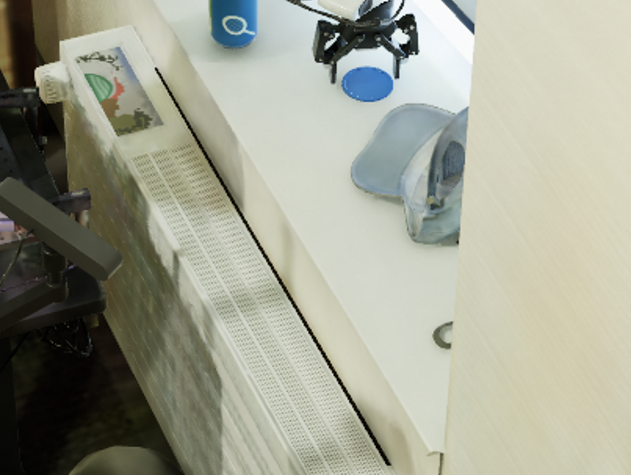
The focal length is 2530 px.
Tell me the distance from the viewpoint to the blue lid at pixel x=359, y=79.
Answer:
about 3.69 m
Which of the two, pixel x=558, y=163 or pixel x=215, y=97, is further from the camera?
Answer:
pixel x=215, y=97
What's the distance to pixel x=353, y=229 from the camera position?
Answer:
about 3.46 m
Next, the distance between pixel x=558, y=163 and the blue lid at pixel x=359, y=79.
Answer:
about 1.12 m
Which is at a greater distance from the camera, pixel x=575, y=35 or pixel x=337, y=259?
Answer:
pixel x=337, y=259
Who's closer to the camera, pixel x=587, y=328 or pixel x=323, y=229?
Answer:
pixel x=587, y=328
